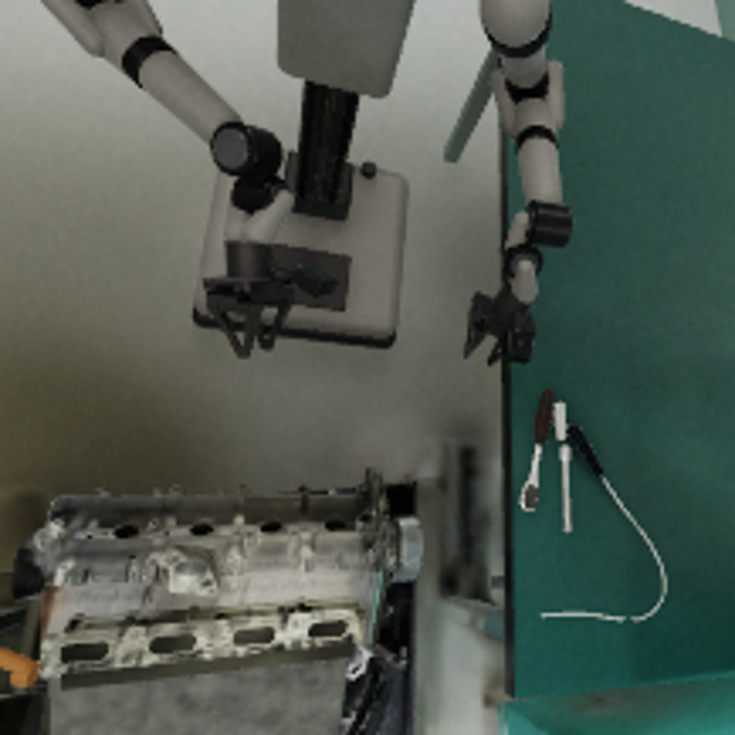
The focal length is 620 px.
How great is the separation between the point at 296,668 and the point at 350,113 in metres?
0.947

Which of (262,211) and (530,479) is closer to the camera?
(262,211)

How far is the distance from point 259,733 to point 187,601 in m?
0.247

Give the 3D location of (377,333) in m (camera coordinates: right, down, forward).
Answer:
(0.049, -0.084, 1.643)

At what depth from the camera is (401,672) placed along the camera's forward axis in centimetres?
152.5

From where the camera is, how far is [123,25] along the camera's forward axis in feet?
2.747

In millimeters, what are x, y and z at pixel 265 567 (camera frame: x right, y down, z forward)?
(-107, 247, 843)

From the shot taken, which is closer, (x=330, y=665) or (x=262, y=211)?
(x=262, y=211)

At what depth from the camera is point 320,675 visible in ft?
2.947

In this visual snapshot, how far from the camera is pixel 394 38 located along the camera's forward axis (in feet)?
2.868

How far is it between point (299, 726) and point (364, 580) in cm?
24.6

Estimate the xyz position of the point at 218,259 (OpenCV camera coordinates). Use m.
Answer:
(-0.314, -0.253, 1.610)

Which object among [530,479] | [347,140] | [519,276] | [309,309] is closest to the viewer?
[519,276]

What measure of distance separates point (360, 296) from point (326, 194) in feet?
0.842

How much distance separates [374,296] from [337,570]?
0.910 metres

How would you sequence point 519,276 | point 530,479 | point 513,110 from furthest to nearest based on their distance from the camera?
point 530,479, point 513,110, point 519,276

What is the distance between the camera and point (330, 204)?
1.595 metres

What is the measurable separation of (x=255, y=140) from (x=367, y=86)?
0.279 metres

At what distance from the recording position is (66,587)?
0.803 metres

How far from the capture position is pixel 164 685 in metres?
0.871

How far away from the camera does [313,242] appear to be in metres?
1.651

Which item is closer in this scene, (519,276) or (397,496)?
(519,276)

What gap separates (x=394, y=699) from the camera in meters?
1.509
